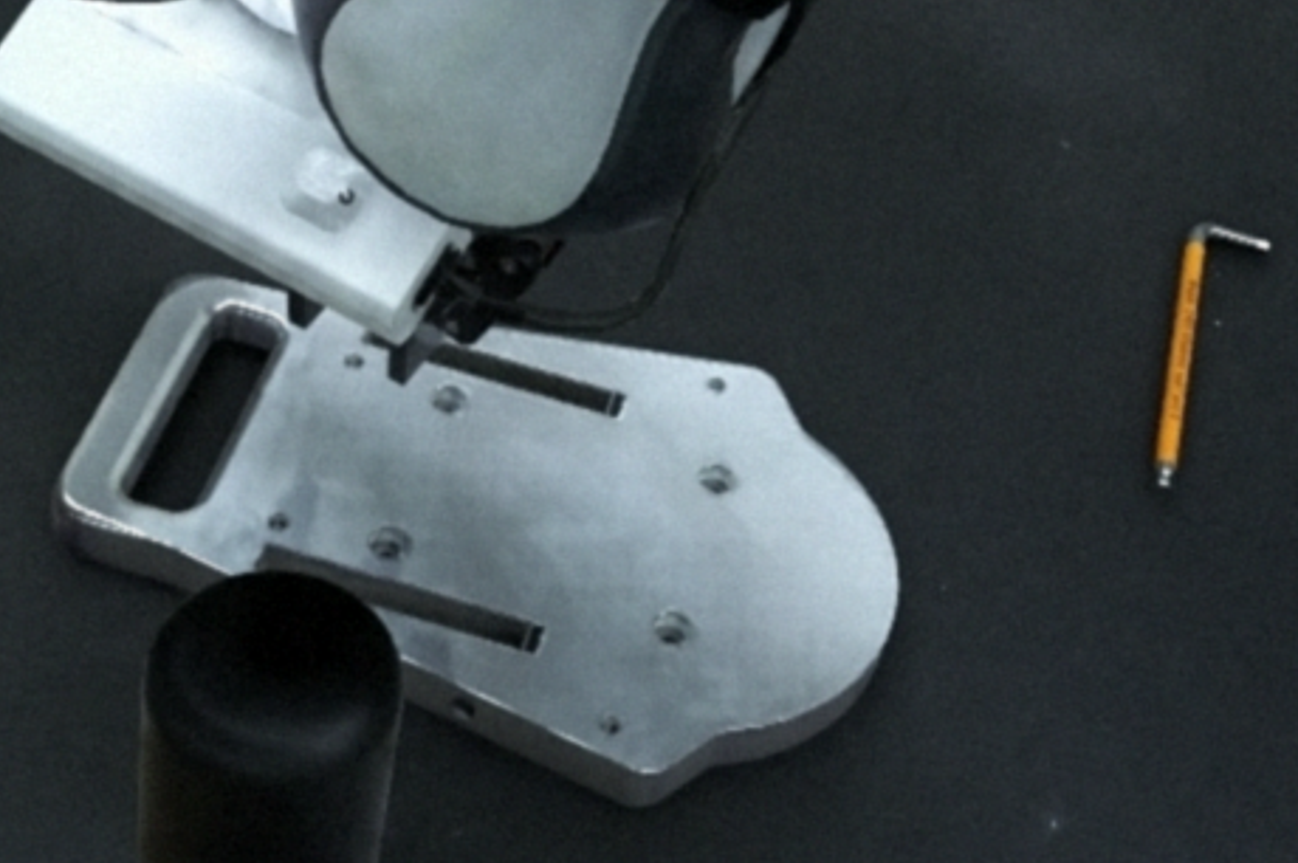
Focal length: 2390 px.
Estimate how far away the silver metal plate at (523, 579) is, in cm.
84.1
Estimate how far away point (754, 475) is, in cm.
85.3
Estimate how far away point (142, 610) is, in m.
0.797
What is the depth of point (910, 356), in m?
0.936
